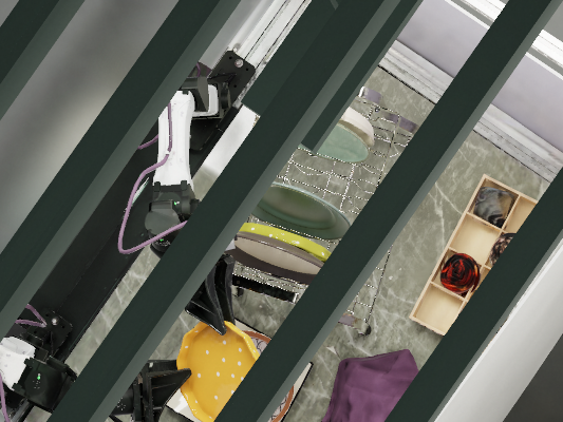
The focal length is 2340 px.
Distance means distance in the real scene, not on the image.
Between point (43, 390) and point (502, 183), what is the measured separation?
1.036 m

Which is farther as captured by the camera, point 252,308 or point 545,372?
point 545,372

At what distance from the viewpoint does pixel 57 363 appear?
3.989m

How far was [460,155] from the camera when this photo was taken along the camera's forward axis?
4.503 metres

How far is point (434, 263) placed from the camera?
176.59 inches

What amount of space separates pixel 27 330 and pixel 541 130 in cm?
106.2

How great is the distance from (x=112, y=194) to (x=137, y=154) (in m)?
0.093

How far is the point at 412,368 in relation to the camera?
4450 mm

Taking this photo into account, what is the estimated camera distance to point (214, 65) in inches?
180.60

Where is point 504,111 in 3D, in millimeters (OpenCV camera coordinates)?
(429, -192, 4515)

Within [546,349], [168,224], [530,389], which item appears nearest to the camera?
[168,224]

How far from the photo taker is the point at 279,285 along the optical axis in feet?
14.830

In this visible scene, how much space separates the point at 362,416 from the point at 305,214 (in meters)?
0.488

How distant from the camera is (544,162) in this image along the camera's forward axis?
4.493 metres

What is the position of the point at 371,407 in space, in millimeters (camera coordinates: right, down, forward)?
(170, 372, 4432)

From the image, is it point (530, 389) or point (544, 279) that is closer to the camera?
point (544, 279)

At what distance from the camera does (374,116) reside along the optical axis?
14.876 ft
